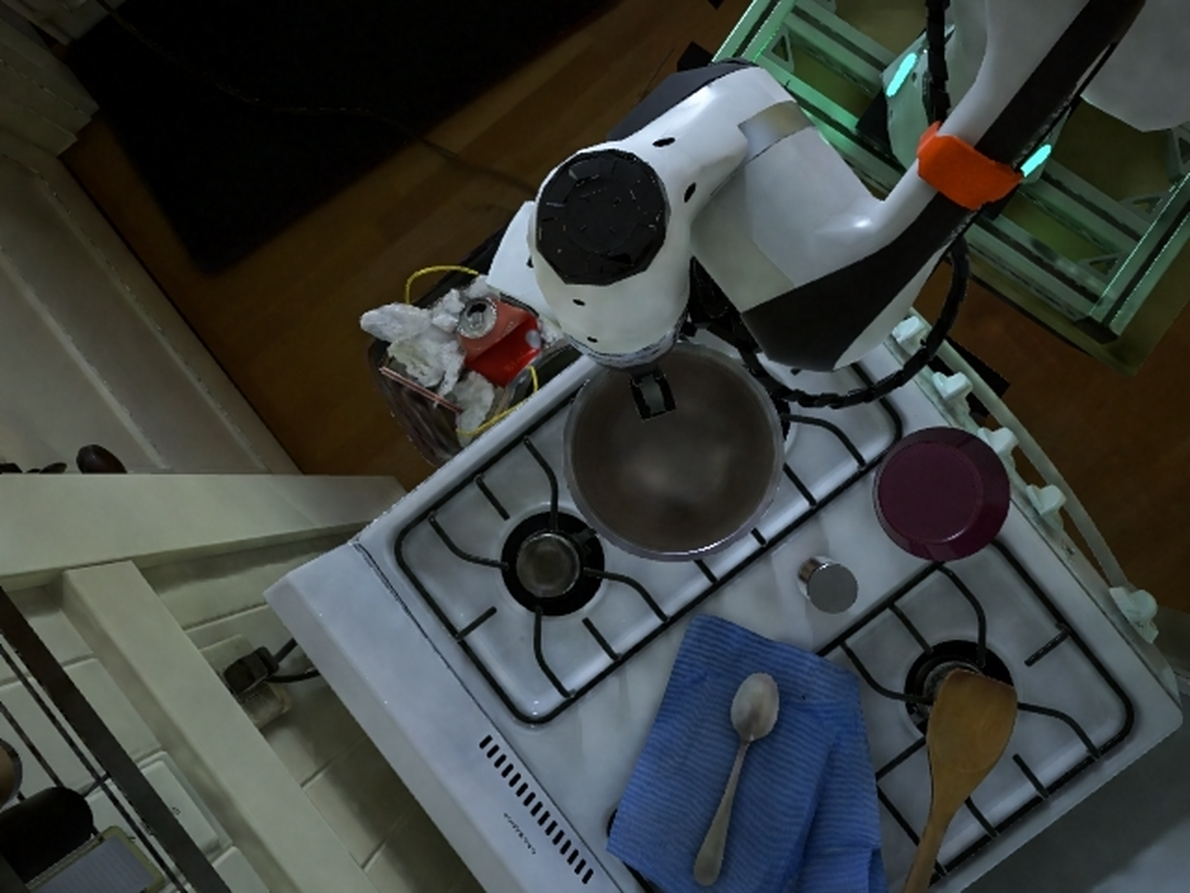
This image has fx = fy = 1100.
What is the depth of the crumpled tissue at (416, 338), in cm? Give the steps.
Actual span ≈ 11.9 cm
Edge pixels: (382, 307), (457, 377)
Span in the image = √((457 − 382)² + (377 − 307)²) = 103 px
Depth = focal length × actual span / span in the image = 1100 × 11.9 / 103 = 127.1 cm
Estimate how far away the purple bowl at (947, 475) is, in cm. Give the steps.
Actual span ≈ 12.0 cm
Edge pixels: (892, 444), (990, 542)
Span in the image = √((990 − 892)² + (542 − 444)²) = 139 px
Depth = focal length × actual span / span in the image = 1100 × 12.0 / 139 = 95.0 cm
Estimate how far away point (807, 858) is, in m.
0.99
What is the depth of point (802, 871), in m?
0.99
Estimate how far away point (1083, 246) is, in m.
1.15
